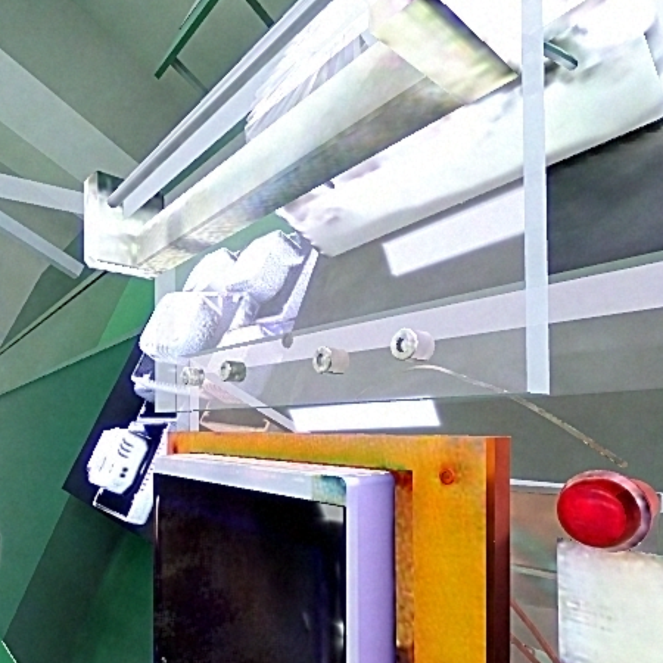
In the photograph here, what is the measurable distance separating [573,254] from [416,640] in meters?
0.131

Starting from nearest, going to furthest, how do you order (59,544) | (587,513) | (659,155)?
(587,513) → (659,155) → (59,544)

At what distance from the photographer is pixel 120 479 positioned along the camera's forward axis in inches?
14.30

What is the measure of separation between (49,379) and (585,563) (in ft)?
3.876

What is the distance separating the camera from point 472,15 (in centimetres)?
8.2

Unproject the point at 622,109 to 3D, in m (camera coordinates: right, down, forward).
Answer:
(0.088, -0.065, 0.178)

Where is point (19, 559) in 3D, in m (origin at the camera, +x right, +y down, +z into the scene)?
(-0.438, 0.318, 0.584)

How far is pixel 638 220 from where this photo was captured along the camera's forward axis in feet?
0.537

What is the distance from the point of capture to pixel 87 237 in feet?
0.557

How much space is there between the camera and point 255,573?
0.107m

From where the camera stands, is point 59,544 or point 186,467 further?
point 59,544

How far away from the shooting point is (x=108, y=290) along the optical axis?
1067mm

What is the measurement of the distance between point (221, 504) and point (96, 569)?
0.416m

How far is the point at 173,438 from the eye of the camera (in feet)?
0.556

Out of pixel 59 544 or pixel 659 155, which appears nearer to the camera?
pixel 659 155

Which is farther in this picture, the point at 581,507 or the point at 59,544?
the point at 59,544

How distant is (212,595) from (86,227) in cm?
13.3

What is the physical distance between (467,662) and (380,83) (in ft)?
0.354

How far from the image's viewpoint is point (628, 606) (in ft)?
0.250

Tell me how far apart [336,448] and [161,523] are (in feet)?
0.237

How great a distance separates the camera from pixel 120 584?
383 millimetres

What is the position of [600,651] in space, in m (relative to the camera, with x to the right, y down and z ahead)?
(0.044, 0.053, 0.077)

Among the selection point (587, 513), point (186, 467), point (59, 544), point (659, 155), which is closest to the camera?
point (587, 513)
